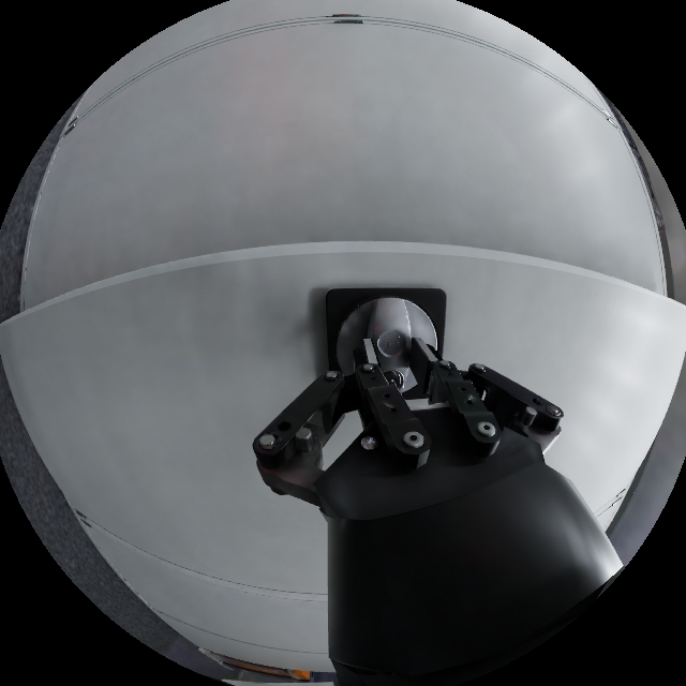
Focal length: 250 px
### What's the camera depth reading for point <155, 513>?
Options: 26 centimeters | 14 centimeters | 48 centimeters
26 centimeters

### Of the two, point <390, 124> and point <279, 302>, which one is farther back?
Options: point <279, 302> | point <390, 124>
point <390, 124>

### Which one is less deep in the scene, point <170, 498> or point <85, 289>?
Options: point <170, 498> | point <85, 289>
point <85, 289>

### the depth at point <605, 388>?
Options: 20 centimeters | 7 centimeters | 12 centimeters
20 centimeters

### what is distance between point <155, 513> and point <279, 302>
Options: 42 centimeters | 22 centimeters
42 centimeters

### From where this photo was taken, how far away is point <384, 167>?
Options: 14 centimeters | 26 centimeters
26 centimeters

